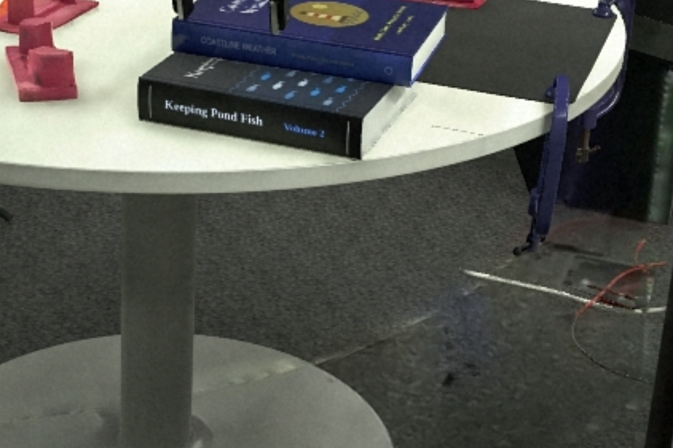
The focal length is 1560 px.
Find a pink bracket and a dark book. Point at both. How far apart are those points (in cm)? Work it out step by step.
Pink bracket: pixel (47, 70), depth ≈ 160.6 cm
Dark book: pixel (228, 86), depth ≈ 156.1 cm
Offset across the image ≈ 19.4 cm
Depth offset = 160.6 - 156.1 = 4.5 cm
Straight-line distance = √(offset across the image² + depth offset²) = √(19.4² + 4.5²) = 19.9 cm
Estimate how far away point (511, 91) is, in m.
1.750
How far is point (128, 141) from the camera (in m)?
1.537
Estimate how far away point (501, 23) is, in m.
1.979
